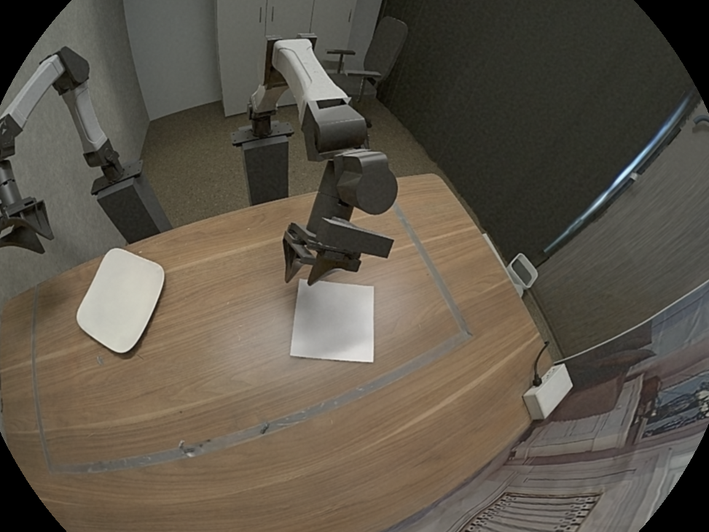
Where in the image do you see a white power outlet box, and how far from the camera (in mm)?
[549, 397], 437 mm

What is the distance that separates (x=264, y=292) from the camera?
50.0 cm

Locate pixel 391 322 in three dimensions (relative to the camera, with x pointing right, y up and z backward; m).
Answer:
(0.074, -0.111, -0.519)

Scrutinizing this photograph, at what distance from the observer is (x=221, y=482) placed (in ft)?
1.018

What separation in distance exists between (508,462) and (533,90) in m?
1.858

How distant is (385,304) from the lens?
0.535 m

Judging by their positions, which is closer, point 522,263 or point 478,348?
point 478,348

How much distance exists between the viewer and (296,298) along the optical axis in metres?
0.507

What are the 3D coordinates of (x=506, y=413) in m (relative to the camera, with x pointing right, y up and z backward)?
(0.330, -0.318, -0.455)

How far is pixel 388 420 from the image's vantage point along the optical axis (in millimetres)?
422

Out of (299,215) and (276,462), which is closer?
(276,462)

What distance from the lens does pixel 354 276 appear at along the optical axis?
553mm

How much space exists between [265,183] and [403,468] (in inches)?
34.99

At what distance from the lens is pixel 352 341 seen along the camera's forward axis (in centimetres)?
48.3

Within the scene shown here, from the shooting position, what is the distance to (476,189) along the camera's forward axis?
1.919 metres

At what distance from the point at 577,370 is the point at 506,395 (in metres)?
0.291

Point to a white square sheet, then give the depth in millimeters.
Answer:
(345, 324), 497 millimeters

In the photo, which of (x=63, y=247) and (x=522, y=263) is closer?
(x=63, y=247)

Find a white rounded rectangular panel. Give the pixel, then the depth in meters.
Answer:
[122, 317], 0.401 meters

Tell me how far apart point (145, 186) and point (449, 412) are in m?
1.068
